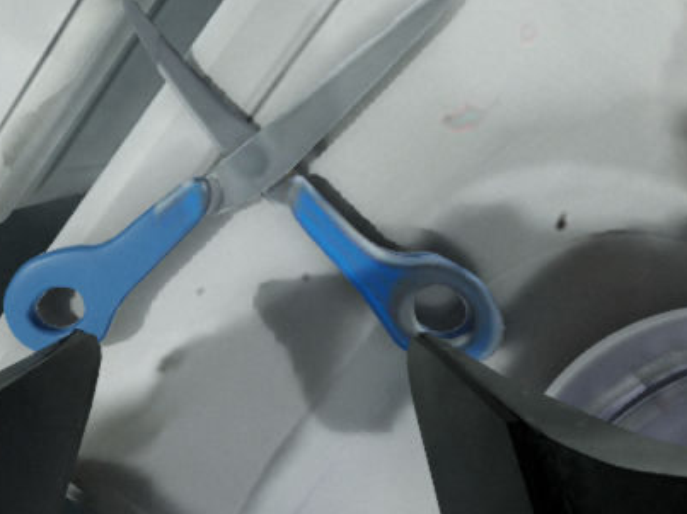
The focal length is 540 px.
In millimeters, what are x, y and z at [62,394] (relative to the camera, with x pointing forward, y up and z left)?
(117, -31, 65)

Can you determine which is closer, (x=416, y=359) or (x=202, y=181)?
(x=416, y=359)

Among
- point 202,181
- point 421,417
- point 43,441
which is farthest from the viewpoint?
point 202,181

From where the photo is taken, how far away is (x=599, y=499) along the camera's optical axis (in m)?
0.074

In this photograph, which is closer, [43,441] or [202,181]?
[43,441]

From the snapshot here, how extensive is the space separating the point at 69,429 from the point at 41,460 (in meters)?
0.014

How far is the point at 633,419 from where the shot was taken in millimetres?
186

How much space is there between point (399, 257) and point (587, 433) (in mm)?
113

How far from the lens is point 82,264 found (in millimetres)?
181

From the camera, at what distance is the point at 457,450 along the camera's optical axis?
117mm

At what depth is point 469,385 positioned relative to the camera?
10.8 centimetres

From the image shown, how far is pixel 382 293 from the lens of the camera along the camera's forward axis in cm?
19.8

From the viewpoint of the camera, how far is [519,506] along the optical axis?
0.296ft

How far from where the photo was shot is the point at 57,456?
0.379ft

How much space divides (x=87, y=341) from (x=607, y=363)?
0.554ft

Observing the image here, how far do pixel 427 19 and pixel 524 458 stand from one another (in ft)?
0.469

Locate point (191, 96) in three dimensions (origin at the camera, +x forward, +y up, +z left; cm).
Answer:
(18.2, 5.7, 5.4)
